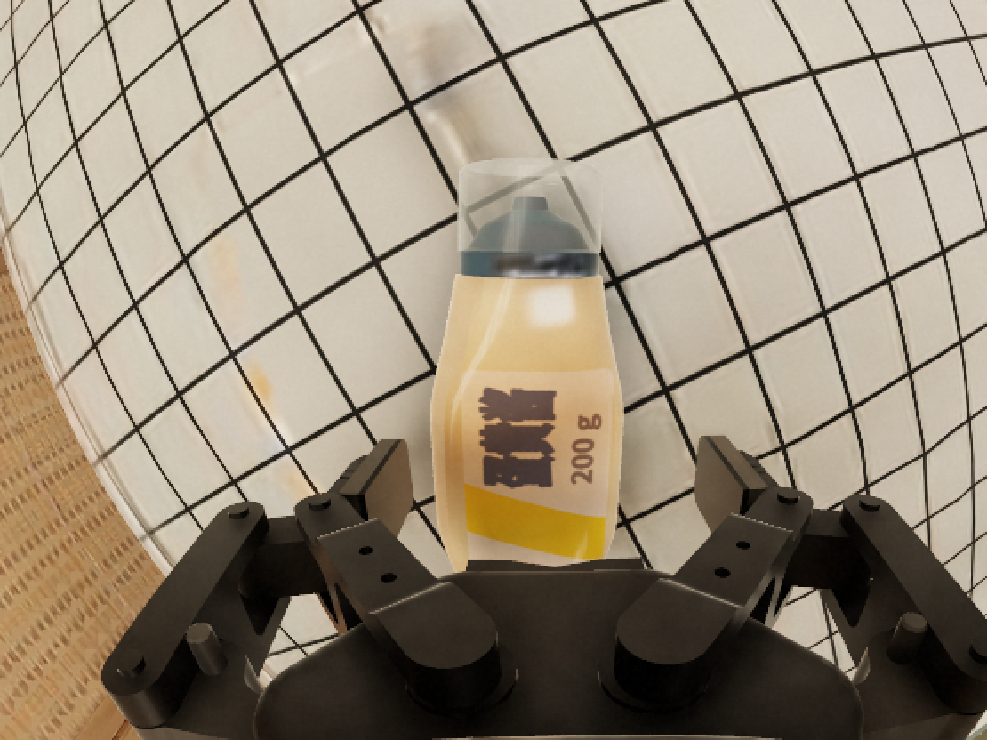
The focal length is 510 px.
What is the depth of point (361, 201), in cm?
17.0
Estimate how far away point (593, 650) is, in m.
0.064
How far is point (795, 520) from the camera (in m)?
0.093
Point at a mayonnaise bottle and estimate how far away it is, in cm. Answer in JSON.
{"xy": [550, 479], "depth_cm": 16.3}
